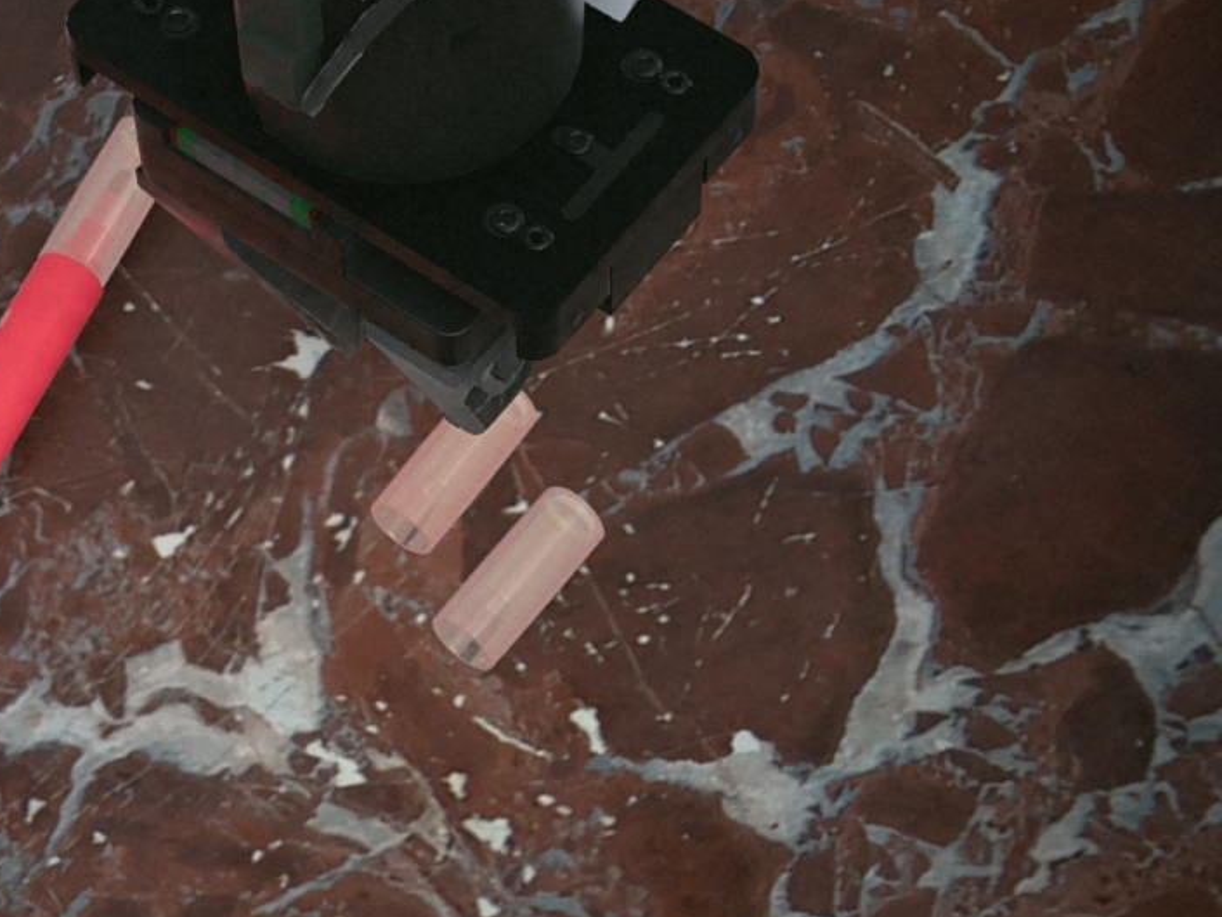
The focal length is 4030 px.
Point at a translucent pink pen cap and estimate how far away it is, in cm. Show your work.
Pixel: (430, 481)
Edges: (426, 440), (483, 487)
Size in the image = √((483 − 426)² + (487 − 440)²) = 74 px
Real size ≈ 1.4 cm
Depth = focal length × real size / size in the image = 4030 × 1.4 / 74 = 76.2 cm
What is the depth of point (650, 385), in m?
0.793
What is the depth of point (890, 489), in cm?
77.9
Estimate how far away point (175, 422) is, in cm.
79.4
